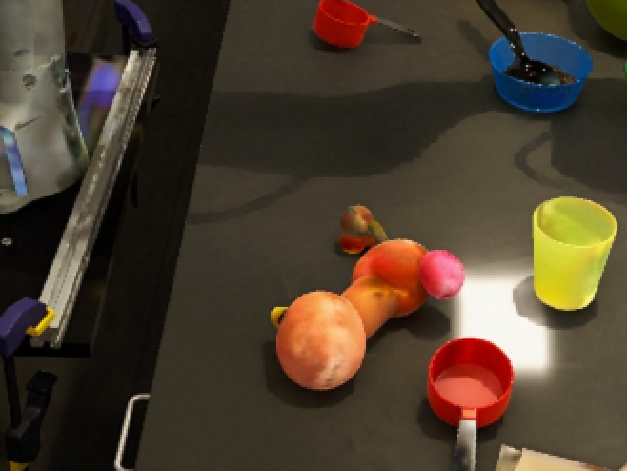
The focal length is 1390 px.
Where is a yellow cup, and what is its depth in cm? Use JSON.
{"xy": [576, 222], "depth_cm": 131.5}
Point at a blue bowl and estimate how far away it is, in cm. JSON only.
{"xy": [582, 65], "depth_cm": 161.2}
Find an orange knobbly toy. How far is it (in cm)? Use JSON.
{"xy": [336, 321], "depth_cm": 116.1}
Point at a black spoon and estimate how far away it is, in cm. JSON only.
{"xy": [521, 73], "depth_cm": 159.4}
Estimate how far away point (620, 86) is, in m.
1.645
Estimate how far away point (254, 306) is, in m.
1.263
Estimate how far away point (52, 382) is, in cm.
132.6
